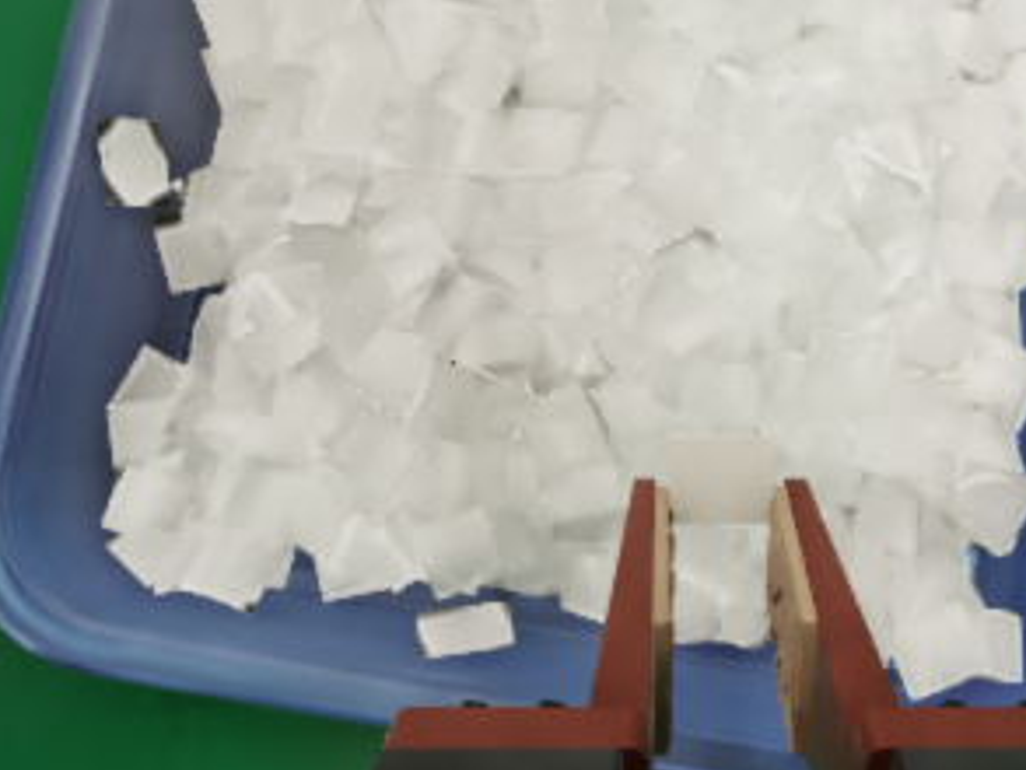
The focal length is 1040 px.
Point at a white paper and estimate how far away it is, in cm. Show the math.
Pixel: (702, 474)
Edges: (669, 479), (773, 479)
Size in pixels = 773 − 669 = 104 px
True size ≈ 1.7 cm
Depth = focal length × true size / size in pixels = 1040 × 1.7 / 104 = 17.0 cm
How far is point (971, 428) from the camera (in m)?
0.238
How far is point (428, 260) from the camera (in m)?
0.236
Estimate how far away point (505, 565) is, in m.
0.241
